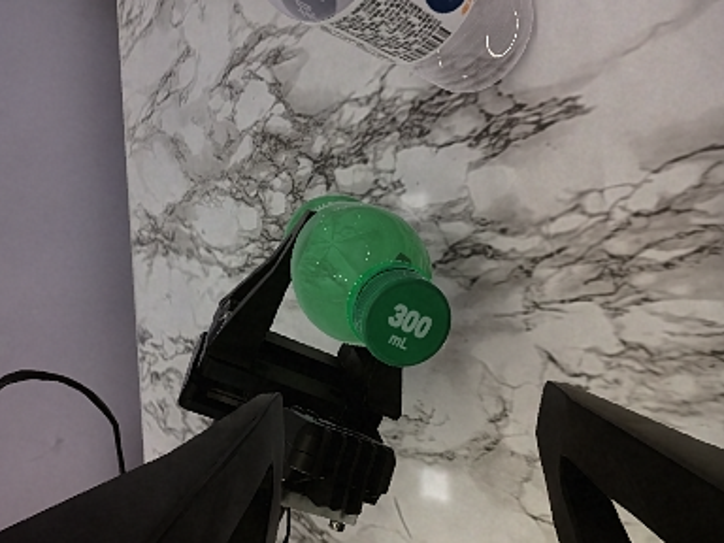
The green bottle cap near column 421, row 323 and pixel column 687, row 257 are 0.159 m apart.
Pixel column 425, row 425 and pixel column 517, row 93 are 0.220 m apart.
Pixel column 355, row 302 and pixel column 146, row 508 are 0.117 m apart.
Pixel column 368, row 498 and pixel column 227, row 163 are 0.378 m apart.
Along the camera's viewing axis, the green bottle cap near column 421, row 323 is 0.151 m out.
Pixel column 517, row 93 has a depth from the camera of 0.279 m.
